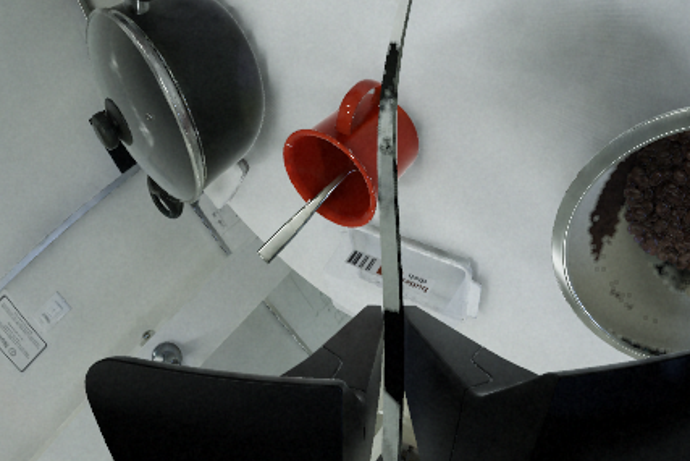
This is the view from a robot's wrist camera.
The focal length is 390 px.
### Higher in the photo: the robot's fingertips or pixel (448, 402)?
the robot's fingertips

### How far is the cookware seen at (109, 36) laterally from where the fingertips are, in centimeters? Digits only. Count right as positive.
-24.5

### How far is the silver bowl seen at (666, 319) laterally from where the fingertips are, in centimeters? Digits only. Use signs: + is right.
+21.7

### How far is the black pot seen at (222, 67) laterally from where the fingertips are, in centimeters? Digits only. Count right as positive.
-13.9

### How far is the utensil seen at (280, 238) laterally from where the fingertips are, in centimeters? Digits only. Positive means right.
-7.9

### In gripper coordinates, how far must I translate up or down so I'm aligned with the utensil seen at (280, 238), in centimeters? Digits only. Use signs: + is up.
-4.0

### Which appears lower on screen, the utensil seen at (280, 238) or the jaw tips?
the jaw tips

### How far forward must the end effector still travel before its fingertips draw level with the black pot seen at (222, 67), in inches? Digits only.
10.2

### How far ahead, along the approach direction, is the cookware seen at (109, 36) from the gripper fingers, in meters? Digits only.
0.220

